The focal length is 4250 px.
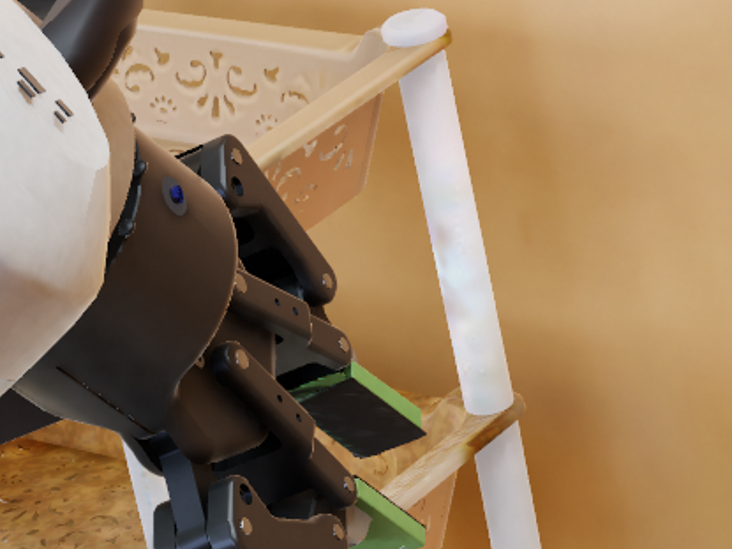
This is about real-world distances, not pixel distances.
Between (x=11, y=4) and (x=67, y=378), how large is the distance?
13.5 cm

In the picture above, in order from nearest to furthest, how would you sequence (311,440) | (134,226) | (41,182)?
(41,182), (134,226), (311,440)

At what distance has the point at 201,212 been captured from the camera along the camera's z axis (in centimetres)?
110.9

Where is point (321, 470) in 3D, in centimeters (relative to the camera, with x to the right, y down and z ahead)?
(-1.2, 5.4, 116.6)

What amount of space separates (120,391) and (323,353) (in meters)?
0.101

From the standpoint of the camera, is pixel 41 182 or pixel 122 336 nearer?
pixel 41 182

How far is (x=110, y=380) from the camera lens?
1102 mm

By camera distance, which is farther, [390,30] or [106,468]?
[106,468]

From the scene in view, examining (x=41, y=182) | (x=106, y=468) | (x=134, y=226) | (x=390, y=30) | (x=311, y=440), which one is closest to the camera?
(x=41, y=182)

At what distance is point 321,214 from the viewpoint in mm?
1446

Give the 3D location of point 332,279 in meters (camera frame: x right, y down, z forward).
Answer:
(-0.010, 0.002, 1.211)

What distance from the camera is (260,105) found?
1502 mm

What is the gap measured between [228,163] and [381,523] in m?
0.110

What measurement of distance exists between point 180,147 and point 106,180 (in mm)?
560

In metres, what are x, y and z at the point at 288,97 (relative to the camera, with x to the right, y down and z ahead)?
(-0.027, -0.062, 1.493)

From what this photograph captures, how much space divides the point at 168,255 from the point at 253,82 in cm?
41.4

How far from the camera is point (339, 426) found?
122.5 centimetres

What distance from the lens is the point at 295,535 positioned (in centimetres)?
114.1

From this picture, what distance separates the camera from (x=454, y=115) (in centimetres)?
146.2

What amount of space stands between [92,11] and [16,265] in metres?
0.127

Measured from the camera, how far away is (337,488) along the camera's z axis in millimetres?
1170

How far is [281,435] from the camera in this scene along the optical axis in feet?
3.784

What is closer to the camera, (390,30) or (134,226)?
(134,226)
